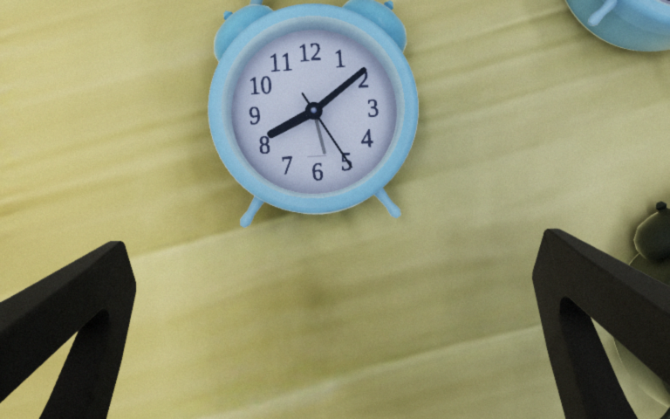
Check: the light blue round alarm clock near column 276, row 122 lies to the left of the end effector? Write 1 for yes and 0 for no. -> 1
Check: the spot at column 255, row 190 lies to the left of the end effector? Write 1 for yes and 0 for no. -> 1
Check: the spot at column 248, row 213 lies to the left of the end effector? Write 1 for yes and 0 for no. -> 1
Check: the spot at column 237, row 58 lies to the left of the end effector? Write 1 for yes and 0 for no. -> 1
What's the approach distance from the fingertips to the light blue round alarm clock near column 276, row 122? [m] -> 0.110
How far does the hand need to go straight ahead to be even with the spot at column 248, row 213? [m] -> 0.090
